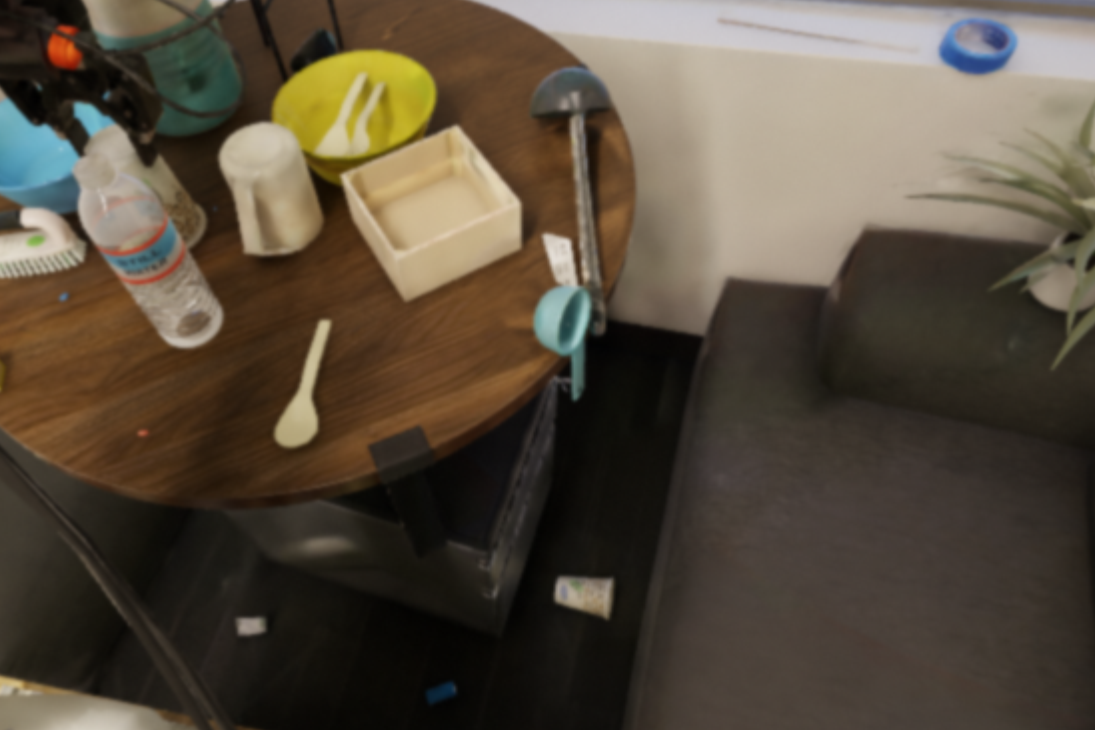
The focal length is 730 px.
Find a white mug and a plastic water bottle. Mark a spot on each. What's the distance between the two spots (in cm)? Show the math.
White mug: at (280, 169), depth: about 68.4 cm
Plastic water bottle: at (182, 287), depth: about 64.6 cm
Offset in the image plane: about 14.2 cm
Depth offset = 68.4 - 64.6 = 3.8 cm
Distance = sqrt(offset in the image plane^2 + depth offset^2) = sqrt(14.2^2 + 3.8^2) = 14.7 cm
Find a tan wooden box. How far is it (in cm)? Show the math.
Pixel: (400, 211)
Opposite edges: (365, 241), (501, 179)
Size in pixels = sqrt((501 - 365)^2 + (241 - 179)^2) = 149 px
Physical size: about 14.7 cm
Depth = focal length * physical size / size in pixels = 730 * 14.7 / 149 = 72.0 cm
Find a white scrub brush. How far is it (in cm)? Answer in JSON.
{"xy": [48, 243], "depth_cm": 76.2}
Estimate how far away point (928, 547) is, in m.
1.191
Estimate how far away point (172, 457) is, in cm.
65.4
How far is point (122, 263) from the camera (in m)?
0.601
